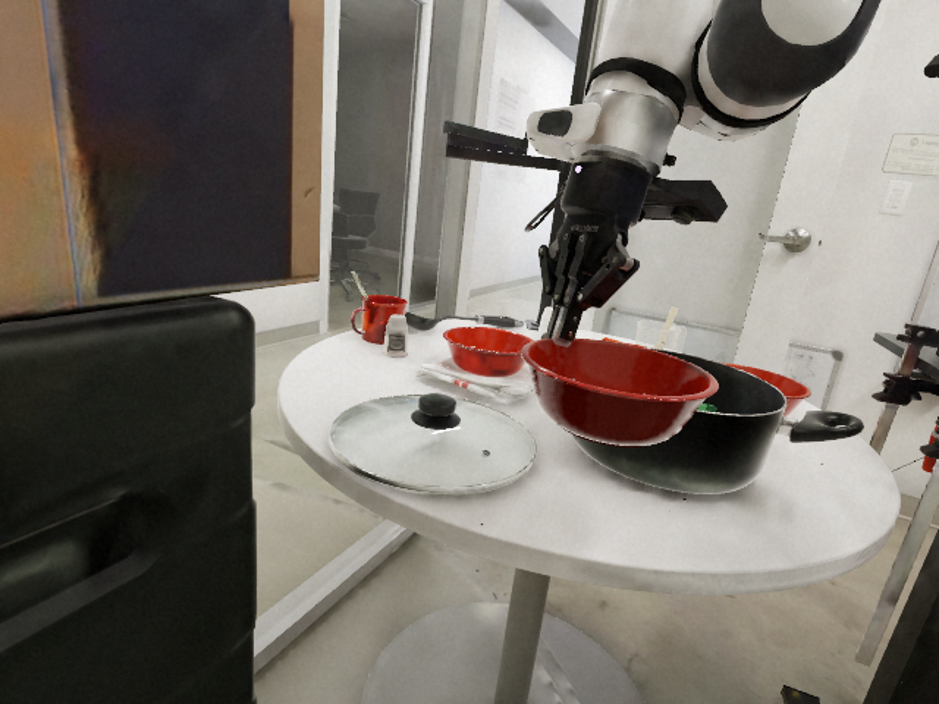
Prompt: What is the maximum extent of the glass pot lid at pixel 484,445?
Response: 24.1 centimetres

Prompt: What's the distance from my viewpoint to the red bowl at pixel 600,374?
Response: 52.8 centimetres

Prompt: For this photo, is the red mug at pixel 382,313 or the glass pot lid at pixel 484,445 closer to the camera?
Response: the glass pot lid

